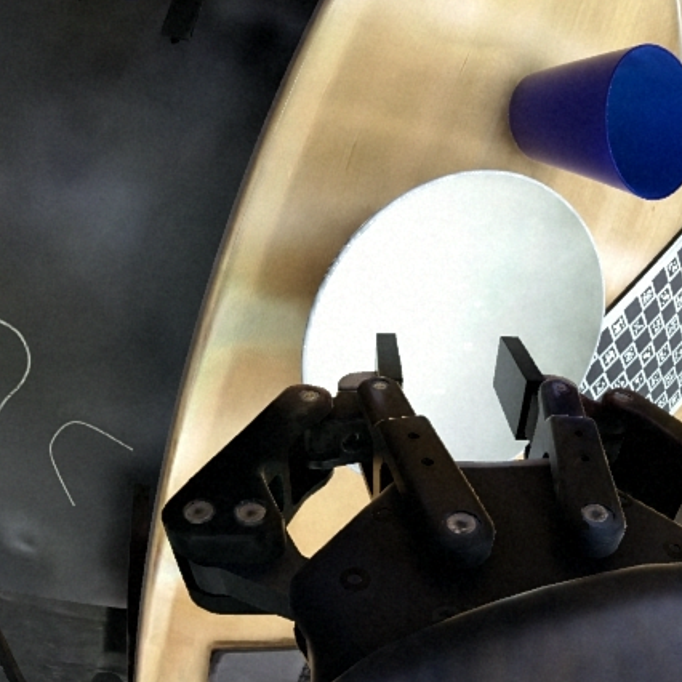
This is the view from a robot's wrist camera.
Which of point (415,481) or the blue cup near (652,119) is the shorter distance from the camera?
Point (415,481).
Identify the one closer to the camera: point (418,495) or point (620,271).
Point (418,495).
How far is point (444,346) from me, looking through this camera? Answer in inches. No need to be exact. Don't use digits.
Twelve inches.
How far from the camera would you say point (599,385) is? Answer in inches. No need to be exact. Don't use digits.
Fifteen inches.
In three-dimensional space, how far apart are point (418,495) and the blue cup near (652,119)? Answer in inches. No need to be exact. Don't use digits.
Eleven inches.
What's the 3D distance point (599,385) to point (415,481)? Answer in inches. No need to be exact. Don't use digits.
Fourteen inches.
